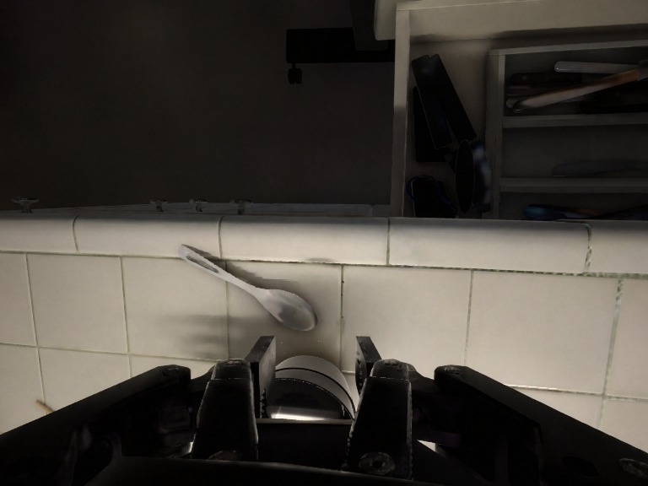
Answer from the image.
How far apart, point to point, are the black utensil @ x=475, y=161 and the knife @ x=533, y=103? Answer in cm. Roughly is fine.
Estimated: 9 cm.
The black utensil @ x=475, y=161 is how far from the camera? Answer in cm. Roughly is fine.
I'd estimate 40 cm.
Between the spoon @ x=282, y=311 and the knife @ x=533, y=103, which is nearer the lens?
The spoon, it seems.
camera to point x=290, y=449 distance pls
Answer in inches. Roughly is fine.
I'd estimate 3 in.
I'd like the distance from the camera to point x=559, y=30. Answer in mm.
387 mm.
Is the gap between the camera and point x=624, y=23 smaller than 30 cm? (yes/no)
No.
